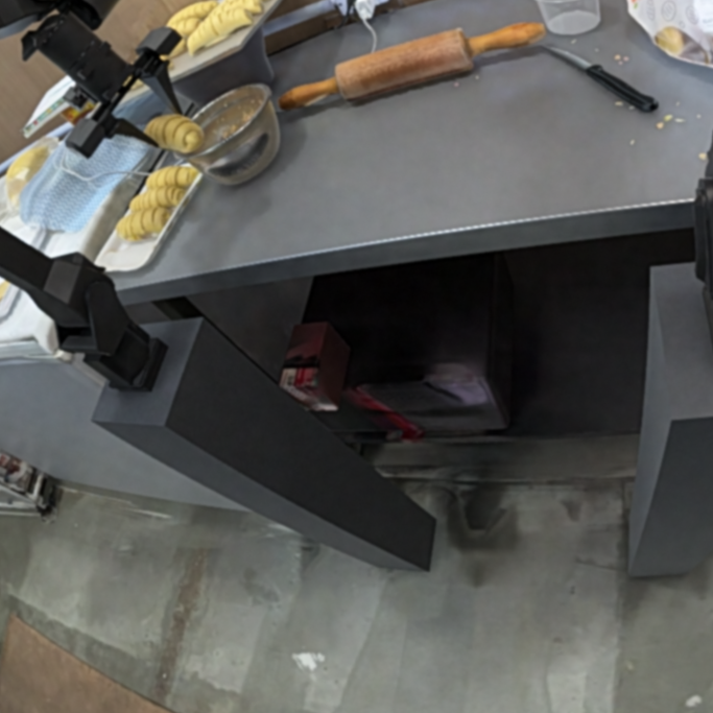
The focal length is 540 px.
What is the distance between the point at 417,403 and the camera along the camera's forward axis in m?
1.037

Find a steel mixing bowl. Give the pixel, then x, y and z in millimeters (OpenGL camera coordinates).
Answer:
(231, 129), at (-201, 354, -780)

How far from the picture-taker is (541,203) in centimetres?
48.5

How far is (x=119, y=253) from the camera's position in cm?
78.9

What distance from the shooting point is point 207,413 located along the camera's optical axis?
24.13 inches

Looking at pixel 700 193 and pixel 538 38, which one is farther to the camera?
pixel 538 38

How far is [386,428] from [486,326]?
348 millimetres

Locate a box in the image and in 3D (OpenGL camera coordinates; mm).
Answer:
(309, 347), at (-86, 17, -983)

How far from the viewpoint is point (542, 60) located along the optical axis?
608mm

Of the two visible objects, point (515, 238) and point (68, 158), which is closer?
point (515, 238)

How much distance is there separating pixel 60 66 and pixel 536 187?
1.761 feet

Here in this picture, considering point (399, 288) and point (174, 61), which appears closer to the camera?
point (174, 61)

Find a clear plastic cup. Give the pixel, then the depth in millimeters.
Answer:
(578, 5), 568 millimeters

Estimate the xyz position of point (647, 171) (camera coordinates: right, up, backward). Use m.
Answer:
(0.284, 0.176, -0.447)

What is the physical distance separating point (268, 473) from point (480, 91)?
1.905ft

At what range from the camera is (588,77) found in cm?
55.3

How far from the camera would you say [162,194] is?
75.7 centimetres

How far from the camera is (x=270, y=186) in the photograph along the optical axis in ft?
2.298

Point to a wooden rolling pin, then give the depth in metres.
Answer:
[408,69], 0.654 metres

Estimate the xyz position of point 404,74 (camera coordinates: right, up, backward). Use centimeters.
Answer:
(6.4, 38.4, -66.2)

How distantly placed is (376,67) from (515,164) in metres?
0.278
